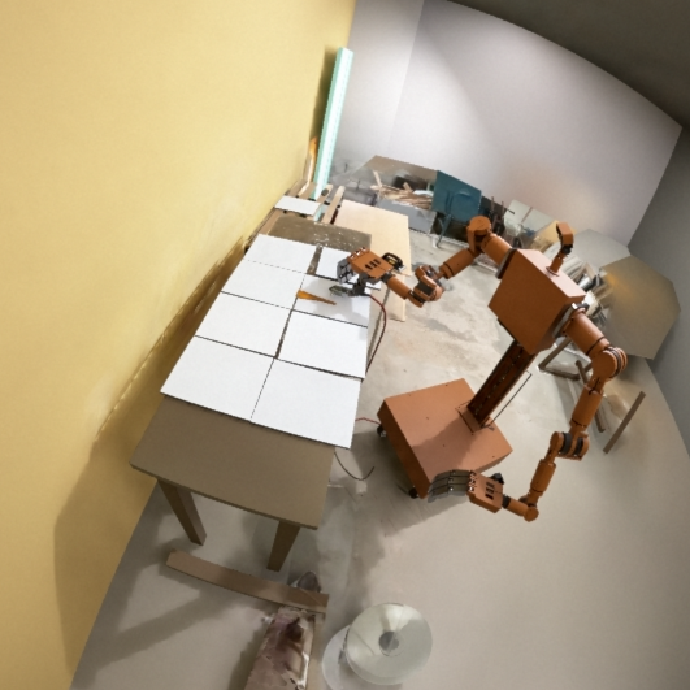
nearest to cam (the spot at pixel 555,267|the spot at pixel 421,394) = spot at pixel 555,267
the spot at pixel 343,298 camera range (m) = 1.48
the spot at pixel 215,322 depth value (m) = 1.22
